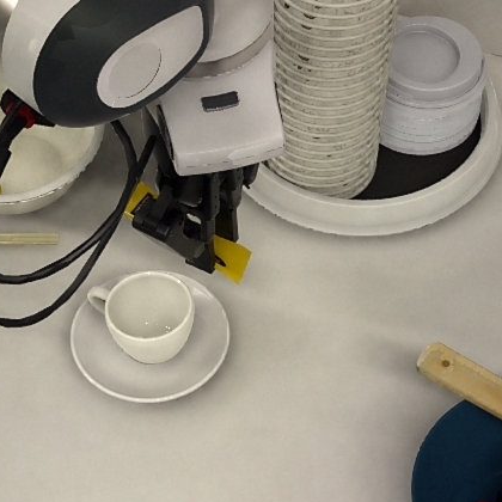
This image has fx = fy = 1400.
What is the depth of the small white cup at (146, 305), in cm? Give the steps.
Actual size: about 6.7 cm
Opposite edges: (127, 277), (177, 352)
Size in the image = sqrt((177 - 127)^2 + (352 - 277)^2) = 90 px
Depth = focal length * actual size / size in the image = 1400 * 6.7 / 90 = 104.2 cm
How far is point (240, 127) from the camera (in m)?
0.78
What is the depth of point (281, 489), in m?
0.97
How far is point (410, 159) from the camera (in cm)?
111.5
